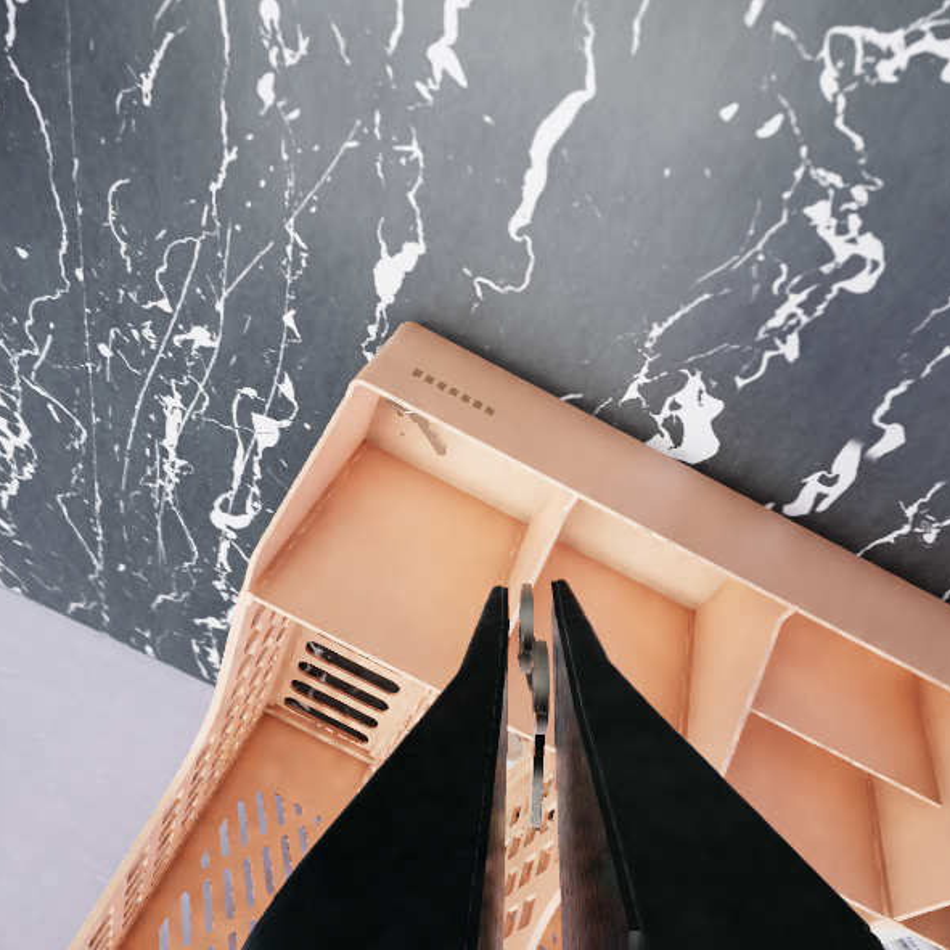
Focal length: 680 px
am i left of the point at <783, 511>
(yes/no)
Yes
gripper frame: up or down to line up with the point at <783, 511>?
It's down.
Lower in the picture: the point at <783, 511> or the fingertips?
In the picture, the fingertips appear lower than the point at <783, 511>.
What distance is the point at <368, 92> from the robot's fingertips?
The gap is 17 cm.
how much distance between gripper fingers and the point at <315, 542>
It's 14 cm.
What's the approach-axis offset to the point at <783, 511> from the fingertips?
12 cm from the fingertips.
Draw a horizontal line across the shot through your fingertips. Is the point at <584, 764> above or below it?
In the shot, the point at <584, 764> is below the fingertips.
